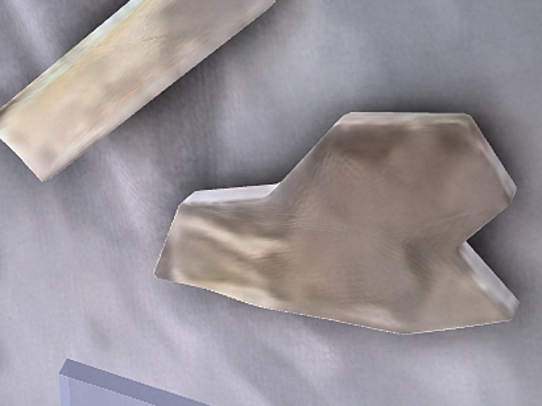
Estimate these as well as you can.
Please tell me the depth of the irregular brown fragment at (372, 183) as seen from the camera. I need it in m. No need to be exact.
0.20

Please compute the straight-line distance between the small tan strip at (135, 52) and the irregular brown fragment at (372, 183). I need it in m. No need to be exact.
0.04

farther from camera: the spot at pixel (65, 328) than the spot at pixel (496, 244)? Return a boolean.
true

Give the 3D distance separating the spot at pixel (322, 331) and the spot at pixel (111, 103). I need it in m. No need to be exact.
0.05

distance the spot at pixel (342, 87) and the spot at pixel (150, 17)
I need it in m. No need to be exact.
0.03

